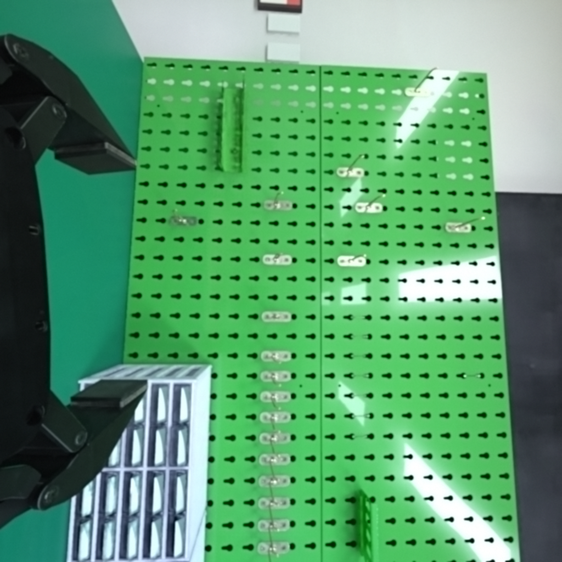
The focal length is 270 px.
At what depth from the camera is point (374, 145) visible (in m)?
0.765

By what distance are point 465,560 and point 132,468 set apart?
82.6 cm

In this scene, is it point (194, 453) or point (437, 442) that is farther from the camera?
point (437, 442)

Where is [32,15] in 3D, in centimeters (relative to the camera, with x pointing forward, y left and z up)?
(40.8, 37.6, 40.2)

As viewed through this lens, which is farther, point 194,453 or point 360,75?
point 360,75

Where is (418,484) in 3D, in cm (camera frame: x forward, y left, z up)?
(68.1, -34.7, -51.4)

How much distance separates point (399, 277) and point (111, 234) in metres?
0.727

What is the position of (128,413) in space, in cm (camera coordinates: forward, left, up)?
(11.8, 6.7, -5.8)

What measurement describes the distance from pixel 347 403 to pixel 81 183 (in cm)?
76.9

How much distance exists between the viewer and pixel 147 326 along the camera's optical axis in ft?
2.261

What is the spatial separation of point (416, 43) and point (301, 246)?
1.009 meters

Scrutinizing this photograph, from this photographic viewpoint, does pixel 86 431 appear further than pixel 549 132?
No

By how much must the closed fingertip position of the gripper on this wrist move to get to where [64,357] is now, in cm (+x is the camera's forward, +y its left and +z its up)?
(32.4, 30.9, -13.9)

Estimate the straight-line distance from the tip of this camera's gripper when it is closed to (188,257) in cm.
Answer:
57.6

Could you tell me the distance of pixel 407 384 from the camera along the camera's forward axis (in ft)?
2.311

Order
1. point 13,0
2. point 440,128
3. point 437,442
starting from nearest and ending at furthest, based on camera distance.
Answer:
1. point 13,0
2. point 437,442
3. point 440,128

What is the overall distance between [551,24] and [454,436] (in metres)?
1.626

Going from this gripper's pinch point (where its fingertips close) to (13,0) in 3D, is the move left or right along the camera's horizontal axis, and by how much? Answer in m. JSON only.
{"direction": "left", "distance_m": 0.294}

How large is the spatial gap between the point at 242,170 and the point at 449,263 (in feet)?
2.035

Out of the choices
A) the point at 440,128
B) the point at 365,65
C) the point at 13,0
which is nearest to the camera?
the point at 13,0

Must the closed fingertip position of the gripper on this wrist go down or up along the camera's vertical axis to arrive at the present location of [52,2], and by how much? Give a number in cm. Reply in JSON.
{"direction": "up", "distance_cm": 45.7}

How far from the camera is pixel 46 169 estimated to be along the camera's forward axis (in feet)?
1.444

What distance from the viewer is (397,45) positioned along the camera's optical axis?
1.045 meters

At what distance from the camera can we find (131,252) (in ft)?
2.317

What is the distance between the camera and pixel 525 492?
0.794m

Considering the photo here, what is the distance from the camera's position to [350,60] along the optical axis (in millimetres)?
1028

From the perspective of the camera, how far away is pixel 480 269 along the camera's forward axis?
0.744 m
